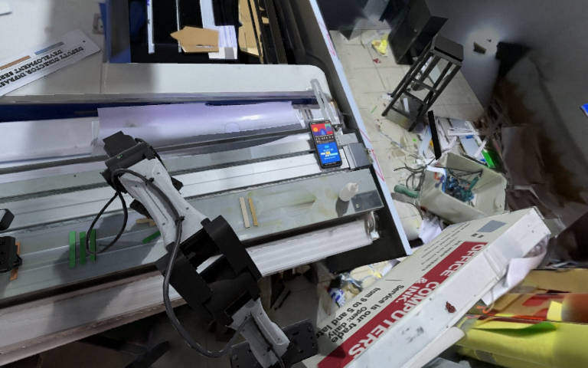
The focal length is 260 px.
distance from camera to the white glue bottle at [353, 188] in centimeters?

75.6 cm

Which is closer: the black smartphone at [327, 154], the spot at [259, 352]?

the spot at [259, 352]

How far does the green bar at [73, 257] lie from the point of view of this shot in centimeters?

61.5 cm

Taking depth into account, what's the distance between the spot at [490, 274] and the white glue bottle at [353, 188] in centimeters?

103.7 cm

